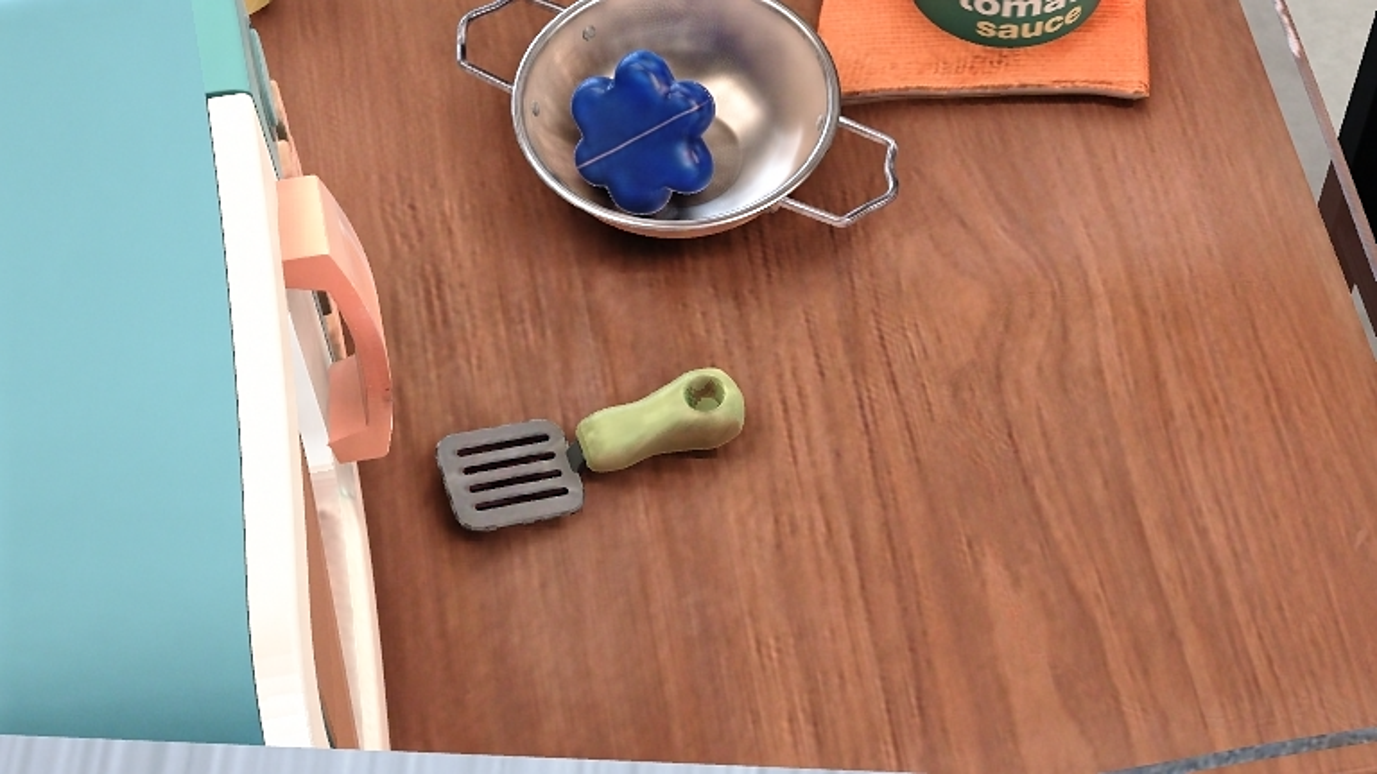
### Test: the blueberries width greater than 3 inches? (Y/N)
N

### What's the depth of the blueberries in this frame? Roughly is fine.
29 inches

